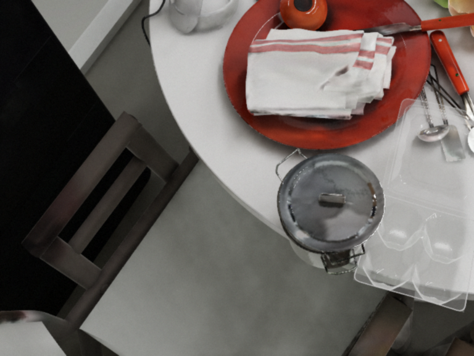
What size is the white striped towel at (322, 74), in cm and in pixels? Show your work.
True size: about 15.6 cm
Edge pixels: (246, 74), (383, 74)
Size in pixels = 383 - 246 = 137 px
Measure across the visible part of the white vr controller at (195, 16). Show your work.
True size: about 8.8 cm
Edge pixels: (170, 16), (233, 16)
Size in pixels = 233 - 170 = 63 px
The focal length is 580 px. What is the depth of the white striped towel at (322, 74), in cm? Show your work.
Distance from the camera = focal length * true size / size in pixels = 580 * 15.6 / 137 = 66.0 cm
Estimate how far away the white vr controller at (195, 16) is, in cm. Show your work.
Distance from the camera = focal length * true size / size in pixels = 580 * 8.8 / 63 = 81.0 cm
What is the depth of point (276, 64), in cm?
68.4
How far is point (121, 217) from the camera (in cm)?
151.7
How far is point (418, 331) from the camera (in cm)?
129.4
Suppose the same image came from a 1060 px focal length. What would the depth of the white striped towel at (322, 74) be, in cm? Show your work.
Distance from the camera = focal length * true size / size in pixels = 1060 * 15.6 / 137 = 120.7 cm
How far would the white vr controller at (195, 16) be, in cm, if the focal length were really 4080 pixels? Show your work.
Distance from the camera = focal length * true size / size in pixels = 4080 * 8.8 / 63 = 569.9 cm
